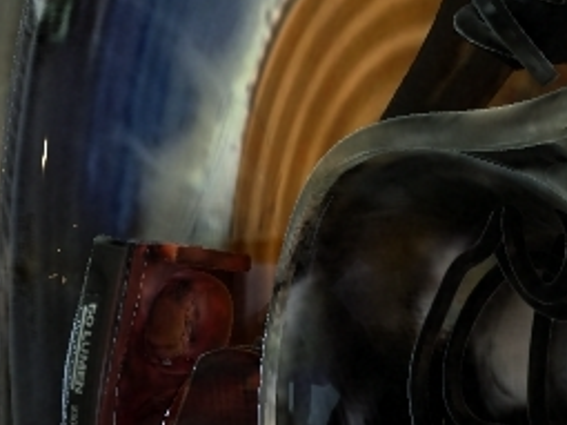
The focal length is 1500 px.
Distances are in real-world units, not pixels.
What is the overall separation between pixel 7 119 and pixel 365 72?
120 millimetres

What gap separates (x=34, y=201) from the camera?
1.308ft

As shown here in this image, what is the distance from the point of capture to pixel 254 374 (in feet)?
1.034

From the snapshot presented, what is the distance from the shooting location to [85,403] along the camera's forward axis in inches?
13.59

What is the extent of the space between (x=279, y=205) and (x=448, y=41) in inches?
2.98

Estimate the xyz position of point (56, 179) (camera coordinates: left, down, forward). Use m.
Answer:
(0.059, -0.009, 0.397)

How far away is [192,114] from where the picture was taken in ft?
1.227

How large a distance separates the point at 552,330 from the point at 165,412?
10.9 cm

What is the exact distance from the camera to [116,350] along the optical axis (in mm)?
340

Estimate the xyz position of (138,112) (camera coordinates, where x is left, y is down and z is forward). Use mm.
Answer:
(36, -25, 385)

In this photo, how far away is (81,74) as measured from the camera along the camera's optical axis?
39.0 cm

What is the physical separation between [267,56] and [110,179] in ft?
0.216

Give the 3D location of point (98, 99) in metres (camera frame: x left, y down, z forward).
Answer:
(0.047, -0.029, 0.390)

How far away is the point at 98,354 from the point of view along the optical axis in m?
0.343

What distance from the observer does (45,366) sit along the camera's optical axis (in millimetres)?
396

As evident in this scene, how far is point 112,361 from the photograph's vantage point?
0.340 metres
